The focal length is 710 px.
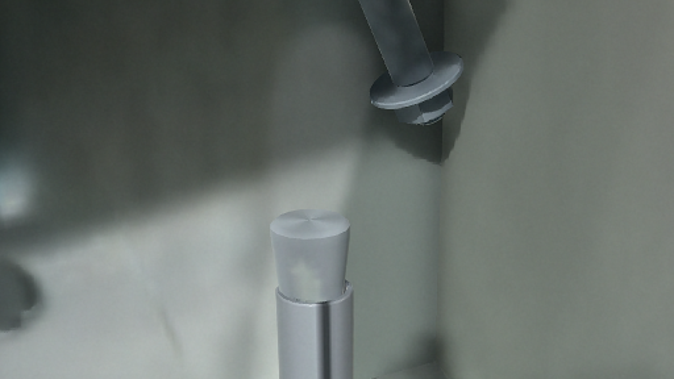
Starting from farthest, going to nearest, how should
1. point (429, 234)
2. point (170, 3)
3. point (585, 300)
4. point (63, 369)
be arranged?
1. point (429, 234)
2. point (63, 369)
3. point (170, 3)
4. point (585, 300)

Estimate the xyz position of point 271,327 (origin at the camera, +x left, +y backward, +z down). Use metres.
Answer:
(0.017, -0.185, 0.036)

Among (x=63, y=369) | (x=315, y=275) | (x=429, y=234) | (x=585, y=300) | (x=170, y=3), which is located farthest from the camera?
(x=429, y=234)

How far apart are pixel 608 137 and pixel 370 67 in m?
0.068

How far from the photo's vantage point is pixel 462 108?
0.169m

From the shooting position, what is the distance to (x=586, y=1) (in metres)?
0.116

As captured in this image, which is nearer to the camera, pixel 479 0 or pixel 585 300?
pixel 585 300

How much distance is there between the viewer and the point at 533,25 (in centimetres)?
13.3

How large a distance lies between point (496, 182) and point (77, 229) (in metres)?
0.094

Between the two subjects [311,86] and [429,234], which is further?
[429,234]

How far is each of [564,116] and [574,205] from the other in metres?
0.016

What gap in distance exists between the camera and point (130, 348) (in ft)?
0.571

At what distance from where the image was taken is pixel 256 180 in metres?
0.170

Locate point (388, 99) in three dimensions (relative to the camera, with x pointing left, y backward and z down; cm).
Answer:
(-1.1, -15.5, -2.0)

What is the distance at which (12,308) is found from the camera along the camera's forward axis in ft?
0.530

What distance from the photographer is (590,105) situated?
4.68 inches

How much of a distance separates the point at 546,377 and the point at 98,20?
0.389 ft

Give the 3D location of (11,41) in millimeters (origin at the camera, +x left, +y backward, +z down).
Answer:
(66, -143, -30)

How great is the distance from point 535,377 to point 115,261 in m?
0.098

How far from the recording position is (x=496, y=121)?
153 millimetres

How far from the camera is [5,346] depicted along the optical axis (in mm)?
164
